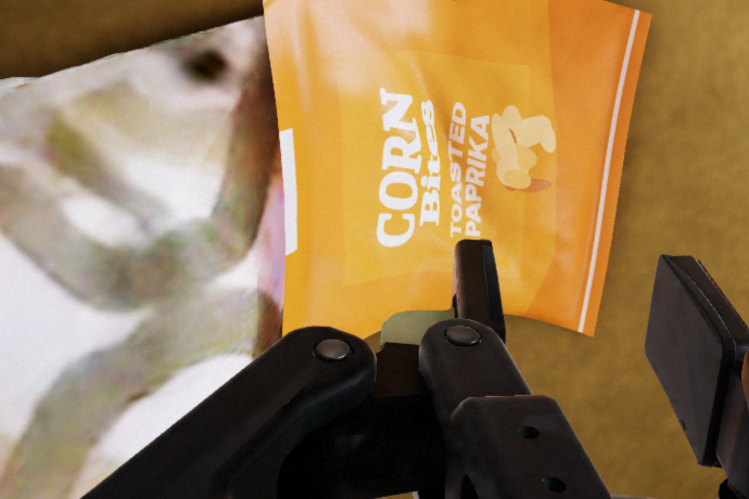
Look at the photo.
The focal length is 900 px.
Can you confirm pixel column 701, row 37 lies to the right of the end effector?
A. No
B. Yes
B.

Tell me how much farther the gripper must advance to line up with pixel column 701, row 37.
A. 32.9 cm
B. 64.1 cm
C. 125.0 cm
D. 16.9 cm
D.

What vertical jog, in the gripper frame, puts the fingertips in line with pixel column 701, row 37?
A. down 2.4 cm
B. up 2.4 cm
B.

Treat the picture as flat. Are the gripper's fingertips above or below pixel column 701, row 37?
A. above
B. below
B.

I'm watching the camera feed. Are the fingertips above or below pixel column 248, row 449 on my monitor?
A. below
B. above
B.

